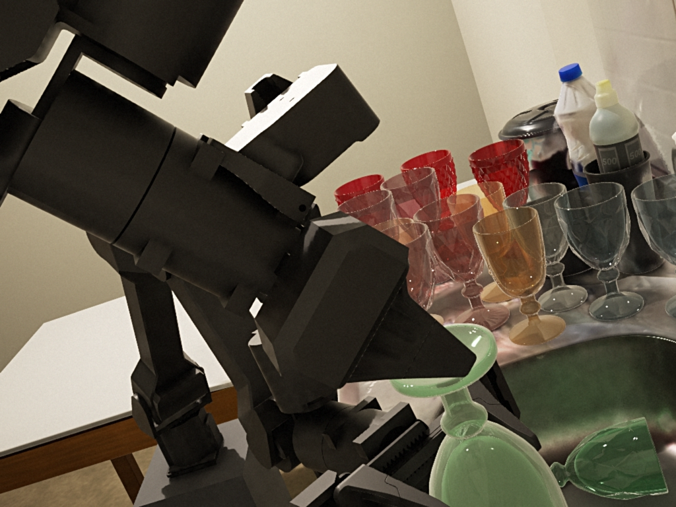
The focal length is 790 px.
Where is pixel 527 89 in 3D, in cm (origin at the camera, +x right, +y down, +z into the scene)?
(48.3, -41.9, 200.8)

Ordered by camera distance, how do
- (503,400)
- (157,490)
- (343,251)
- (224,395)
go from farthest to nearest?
(224,395)
(157,490)
(503,400)
(343,251)

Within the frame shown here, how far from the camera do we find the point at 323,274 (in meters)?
0.270

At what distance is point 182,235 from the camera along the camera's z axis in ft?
1.039

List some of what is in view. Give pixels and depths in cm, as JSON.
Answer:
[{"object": "detergent bottle", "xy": [607, 130], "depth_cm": 97.1}, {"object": "blue goblet", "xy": [600, 228], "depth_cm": 89.7}, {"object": "green goblet", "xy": [634, 456], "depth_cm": 80.8}, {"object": "amber goblet", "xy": [511, 266], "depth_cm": 92.0}]

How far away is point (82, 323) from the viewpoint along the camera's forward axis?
2.201 metres

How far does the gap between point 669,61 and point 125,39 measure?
892 mm

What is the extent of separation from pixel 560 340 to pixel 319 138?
69.2 cm

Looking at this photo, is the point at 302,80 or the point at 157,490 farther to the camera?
the point at 157,490

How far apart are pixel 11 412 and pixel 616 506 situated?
4.483 ft

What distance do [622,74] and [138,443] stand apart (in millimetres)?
1109

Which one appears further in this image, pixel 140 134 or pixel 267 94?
pixel 267 94

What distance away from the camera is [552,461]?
0.938 m

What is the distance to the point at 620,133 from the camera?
966 mm

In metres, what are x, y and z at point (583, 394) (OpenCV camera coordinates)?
(0.293, 0.168, 0.938)

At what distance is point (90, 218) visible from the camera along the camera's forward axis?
31.2 cm

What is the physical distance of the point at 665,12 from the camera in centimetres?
97.2

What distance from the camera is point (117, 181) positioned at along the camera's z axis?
11.97 inches
